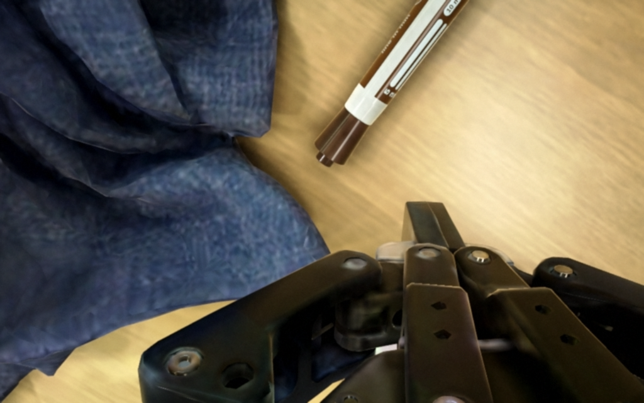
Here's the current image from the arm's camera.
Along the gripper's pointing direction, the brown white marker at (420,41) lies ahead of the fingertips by 0.07 m.
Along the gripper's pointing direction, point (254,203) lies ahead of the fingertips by 0.06 m.
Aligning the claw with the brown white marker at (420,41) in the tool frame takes 0.01 m right and 0.06 m up.
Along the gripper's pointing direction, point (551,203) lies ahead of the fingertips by 0.09 m.
